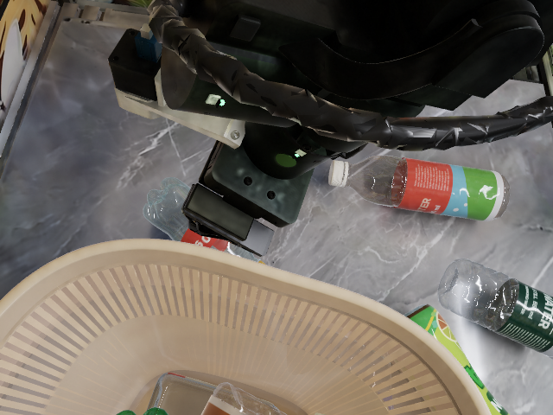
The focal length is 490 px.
Check whether the distance from the camera to the clear plastic bottle seen at <460, 286> is below 26 in.
Answer: yes
Which has the larger depth value, the spot at <333, 54> or the spot at <71, 148>?
Answer: spot at <71, 148>
How far away from the viewer does the spot at <73, 131> sit? Use inches. Leave out the unit.
Answer: 23.8
Give the depth of the spot at <7, 93> relative to the camera. Use inches. Leave out the unit.
Answer: 24.9
Distance, the spot at <135, 233> to the clear plastic bottle seen at <460, 286>? Use inches. Leave out the unit.
Answer: 14.1
Depth-wise, the spot at <261, 10> or the spot at <135, 233>: which comes first?
Answer: spot at <261, 10>
